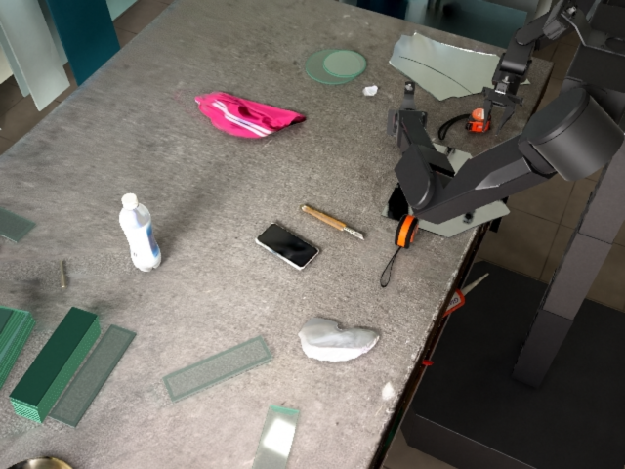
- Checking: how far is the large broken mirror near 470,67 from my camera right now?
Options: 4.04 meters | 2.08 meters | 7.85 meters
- 2.08 meters
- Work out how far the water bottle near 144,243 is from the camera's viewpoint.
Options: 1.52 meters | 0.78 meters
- 1.52 meters
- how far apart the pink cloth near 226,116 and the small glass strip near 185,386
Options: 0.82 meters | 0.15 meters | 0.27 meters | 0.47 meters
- 0.82 meters
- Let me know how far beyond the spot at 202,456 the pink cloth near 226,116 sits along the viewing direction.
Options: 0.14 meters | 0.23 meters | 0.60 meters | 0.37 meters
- 0.60 meters
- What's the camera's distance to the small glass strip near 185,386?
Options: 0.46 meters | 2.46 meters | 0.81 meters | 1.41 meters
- 1.41 meters
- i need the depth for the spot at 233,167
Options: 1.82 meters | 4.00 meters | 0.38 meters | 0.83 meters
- 1.82 meters
